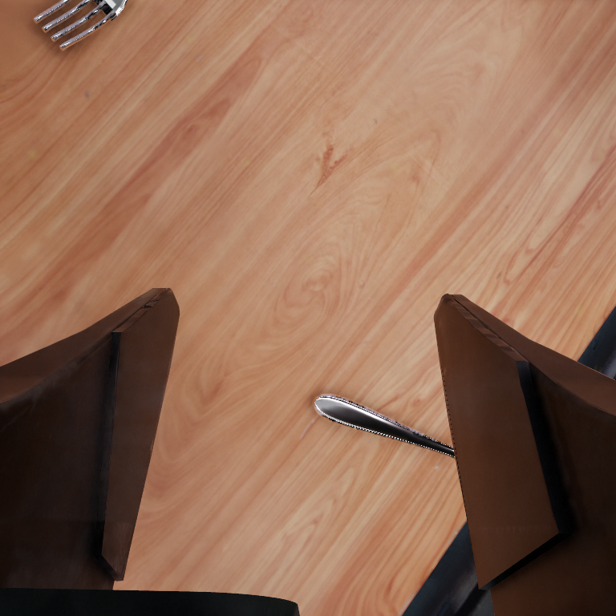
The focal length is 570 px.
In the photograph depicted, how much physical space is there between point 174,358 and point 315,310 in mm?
79

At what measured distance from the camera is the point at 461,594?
358 millimetres

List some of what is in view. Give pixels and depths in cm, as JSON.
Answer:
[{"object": "silver fork", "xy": [106, 5], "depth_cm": 27.0}]

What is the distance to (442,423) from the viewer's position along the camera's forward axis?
33.8 cm

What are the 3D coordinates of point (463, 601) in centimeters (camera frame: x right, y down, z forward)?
(9.7, 18.3, 35.7)

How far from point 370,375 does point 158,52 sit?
0.661 ft

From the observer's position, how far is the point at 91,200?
27.5 centimetres

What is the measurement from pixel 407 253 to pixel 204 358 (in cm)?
12.9

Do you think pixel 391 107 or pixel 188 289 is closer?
pixel 188 289

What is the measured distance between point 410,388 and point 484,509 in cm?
21.8

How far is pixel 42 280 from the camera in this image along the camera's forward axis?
0.269 m

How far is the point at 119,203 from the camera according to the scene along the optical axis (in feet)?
0.914

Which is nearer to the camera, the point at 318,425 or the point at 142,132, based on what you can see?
the point at 142,132

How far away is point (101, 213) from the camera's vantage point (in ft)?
0.906

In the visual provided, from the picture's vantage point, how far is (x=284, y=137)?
0.993ft

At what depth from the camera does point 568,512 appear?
0.274 feet

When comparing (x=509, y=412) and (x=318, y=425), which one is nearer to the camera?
(x=509, y=412)

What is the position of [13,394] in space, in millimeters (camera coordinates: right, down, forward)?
(-41, 12, 79)
